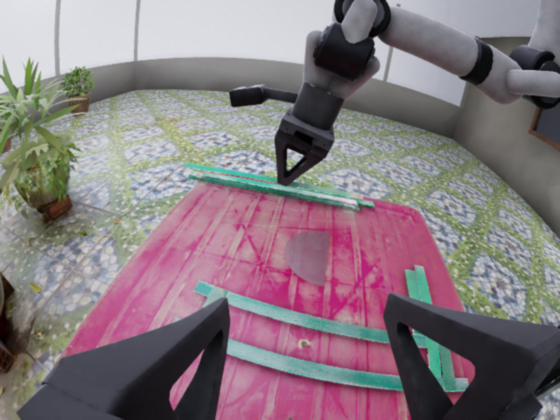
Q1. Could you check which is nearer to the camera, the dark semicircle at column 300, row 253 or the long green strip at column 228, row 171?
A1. I'd say the dark semicircle.

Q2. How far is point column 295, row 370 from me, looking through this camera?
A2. I'd say 7.1 in.

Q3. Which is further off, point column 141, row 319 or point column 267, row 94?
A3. Point column 267, row 94 is the more distant one.

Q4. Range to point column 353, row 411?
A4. 6.0 in.

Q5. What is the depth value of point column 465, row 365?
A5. Approximately 7.0 in.

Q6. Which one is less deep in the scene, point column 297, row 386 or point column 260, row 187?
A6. The nearer one is point column 297, row 386.

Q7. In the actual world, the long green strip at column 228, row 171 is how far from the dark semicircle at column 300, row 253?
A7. roughly 6.6 in

